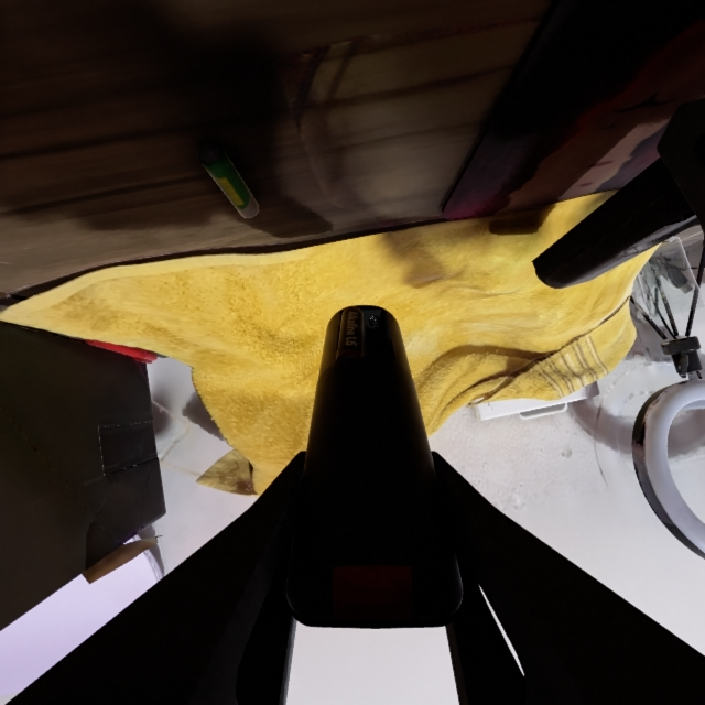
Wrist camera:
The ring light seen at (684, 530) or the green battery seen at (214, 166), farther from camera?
ring light

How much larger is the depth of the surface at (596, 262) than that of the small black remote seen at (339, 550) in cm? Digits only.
12

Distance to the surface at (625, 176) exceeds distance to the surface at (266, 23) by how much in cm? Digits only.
14

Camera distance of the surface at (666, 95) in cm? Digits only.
16

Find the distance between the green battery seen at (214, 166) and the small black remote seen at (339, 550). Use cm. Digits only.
14

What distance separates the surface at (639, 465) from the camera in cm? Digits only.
42

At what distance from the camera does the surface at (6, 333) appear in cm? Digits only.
24

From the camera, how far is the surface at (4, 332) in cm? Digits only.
24

